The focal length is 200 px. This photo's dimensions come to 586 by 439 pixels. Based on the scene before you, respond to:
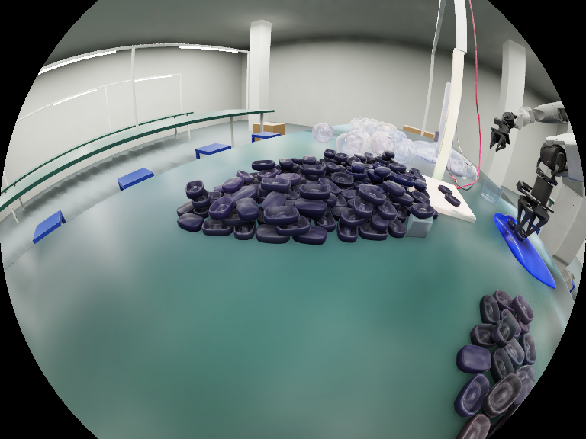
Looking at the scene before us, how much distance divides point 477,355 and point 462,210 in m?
0.379

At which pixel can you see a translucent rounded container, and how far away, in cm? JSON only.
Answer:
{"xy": [324, 130], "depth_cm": 80.7}

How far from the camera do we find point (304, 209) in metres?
0.291

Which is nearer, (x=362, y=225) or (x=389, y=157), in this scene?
(x=362, y=225)

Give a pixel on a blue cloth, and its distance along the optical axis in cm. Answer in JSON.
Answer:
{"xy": [519, 248], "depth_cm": 26.2}

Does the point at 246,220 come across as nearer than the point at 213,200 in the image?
Yes

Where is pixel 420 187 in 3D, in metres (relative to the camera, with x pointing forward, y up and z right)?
(0.405, 0.074, 0.299)

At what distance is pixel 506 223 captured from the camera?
13.84 inches

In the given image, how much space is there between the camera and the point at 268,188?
12.77 inches

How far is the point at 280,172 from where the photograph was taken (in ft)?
1.560

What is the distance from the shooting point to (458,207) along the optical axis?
384 mm

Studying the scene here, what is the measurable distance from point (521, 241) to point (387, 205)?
44.4 cm

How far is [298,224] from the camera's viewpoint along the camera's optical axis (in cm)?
29.4

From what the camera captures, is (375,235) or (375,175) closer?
(375,235)

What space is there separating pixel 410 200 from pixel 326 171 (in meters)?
0.207

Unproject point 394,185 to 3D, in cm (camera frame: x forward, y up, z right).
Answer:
(35.3, 6.5, 19.6)

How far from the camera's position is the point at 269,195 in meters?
0.322

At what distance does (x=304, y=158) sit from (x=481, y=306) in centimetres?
44.8

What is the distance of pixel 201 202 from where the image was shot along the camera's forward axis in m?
0.295
